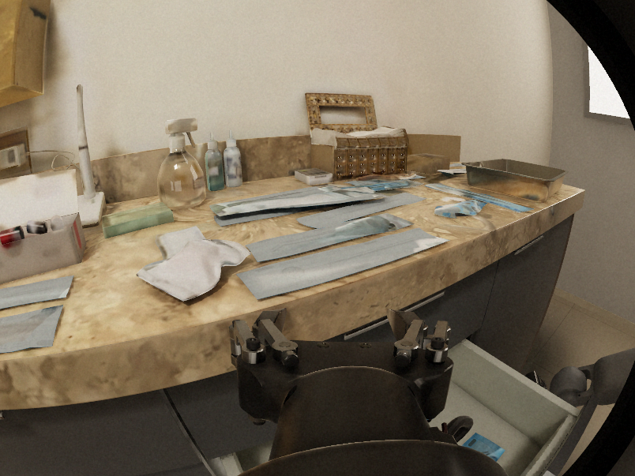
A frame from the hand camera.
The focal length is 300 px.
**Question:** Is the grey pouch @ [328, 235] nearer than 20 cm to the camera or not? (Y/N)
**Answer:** N

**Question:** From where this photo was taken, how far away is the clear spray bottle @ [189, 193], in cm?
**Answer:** Roughly 47.2 cm from the viewpoint.

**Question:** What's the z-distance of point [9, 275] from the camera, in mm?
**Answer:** It's 223 mm away.

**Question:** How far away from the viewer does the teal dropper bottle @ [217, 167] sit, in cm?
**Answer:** About 59.3 cm from the camera.

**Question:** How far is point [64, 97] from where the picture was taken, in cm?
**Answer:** Its depth is about 44.2 cm.

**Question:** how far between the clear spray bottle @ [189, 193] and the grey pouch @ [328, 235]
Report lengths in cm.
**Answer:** My estimate is 27.1 cm.

